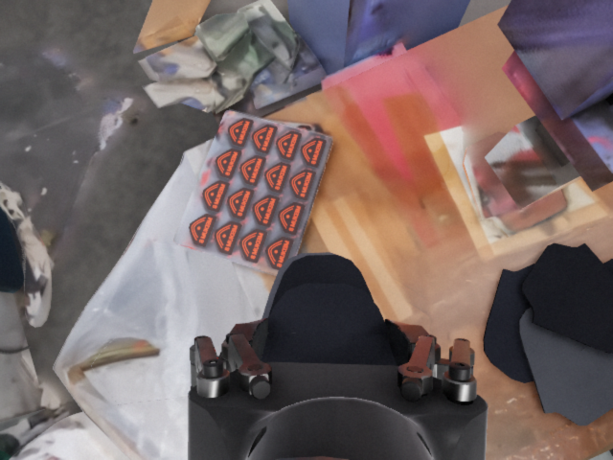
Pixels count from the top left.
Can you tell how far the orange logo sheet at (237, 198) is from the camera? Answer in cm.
I'd say 44.5 cm.

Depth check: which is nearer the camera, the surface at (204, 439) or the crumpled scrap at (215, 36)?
The surface at (204, 439) is nearer.

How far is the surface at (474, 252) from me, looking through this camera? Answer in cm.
Approximately 43.2 cm.

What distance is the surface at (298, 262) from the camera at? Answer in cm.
Somewhere near 31.6 cm.

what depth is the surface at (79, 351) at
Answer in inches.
30.2 in, roughly.

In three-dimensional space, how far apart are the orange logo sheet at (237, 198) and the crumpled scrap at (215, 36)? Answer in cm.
My estimate is 26.9 cm.

